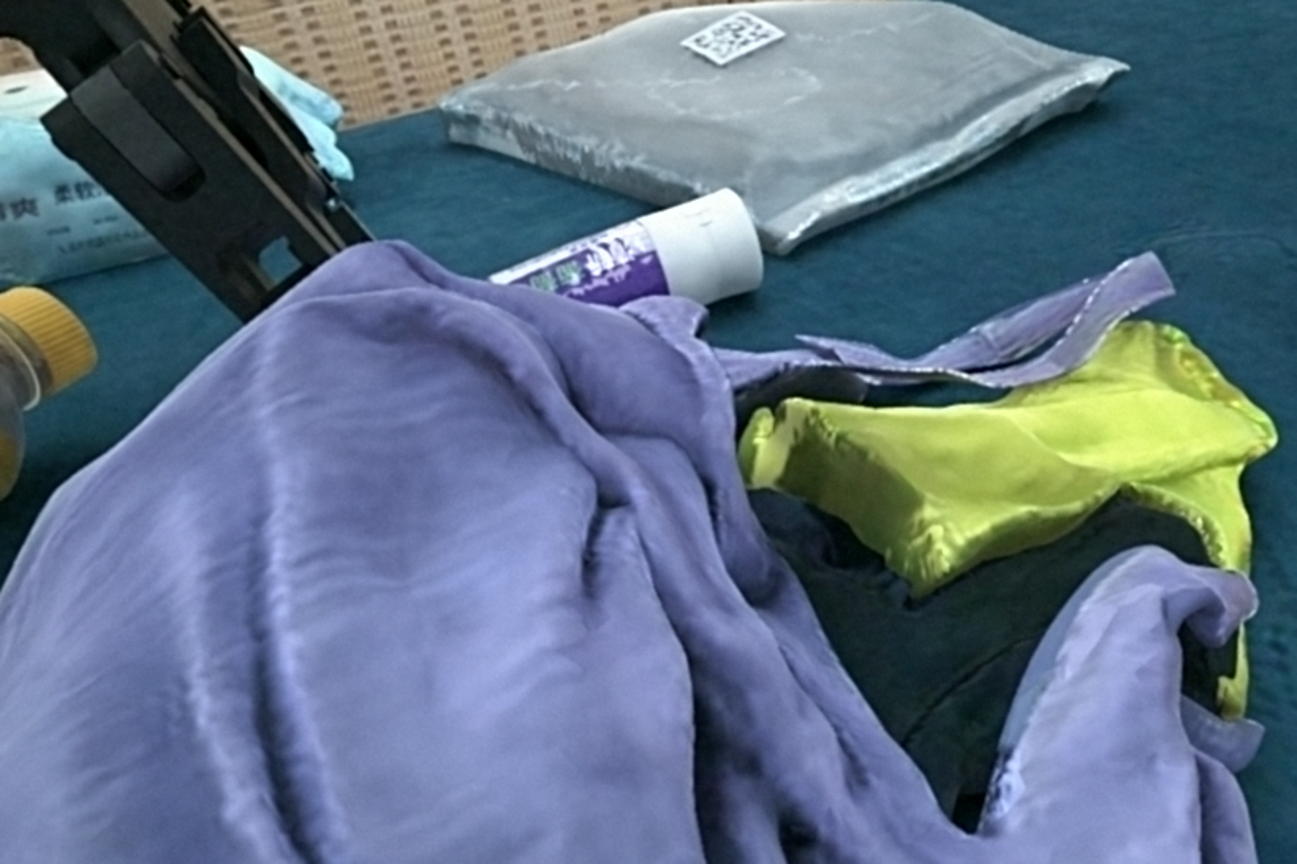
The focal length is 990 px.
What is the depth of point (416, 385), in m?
0.12
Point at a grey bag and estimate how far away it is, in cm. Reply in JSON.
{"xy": [797, 143], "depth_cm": 37.3}
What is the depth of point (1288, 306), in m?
0.28
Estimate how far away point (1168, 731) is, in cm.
10.6
